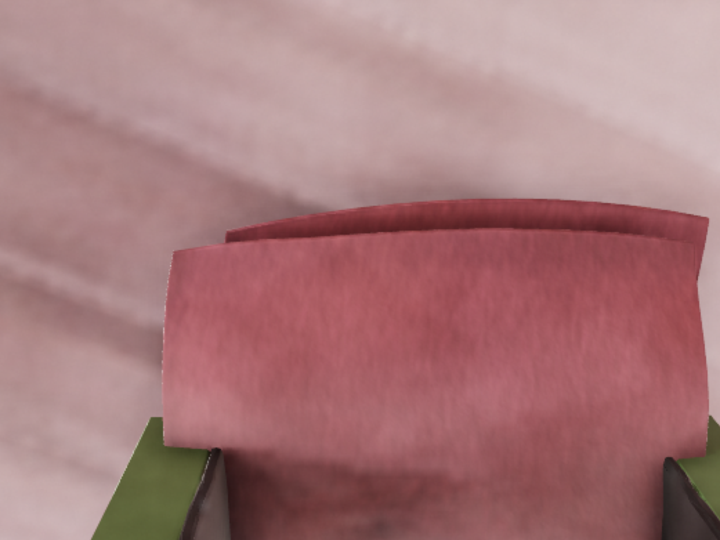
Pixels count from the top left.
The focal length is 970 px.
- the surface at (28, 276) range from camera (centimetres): 12.3
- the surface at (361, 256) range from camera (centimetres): 8.9
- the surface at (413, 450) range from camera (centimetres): 8.9
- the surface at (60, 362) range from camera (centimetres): 12.6
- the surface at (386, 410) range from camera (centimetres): 9.0
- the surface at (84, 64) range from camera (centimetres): 11.1
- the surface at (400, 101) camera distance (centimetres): 11.2
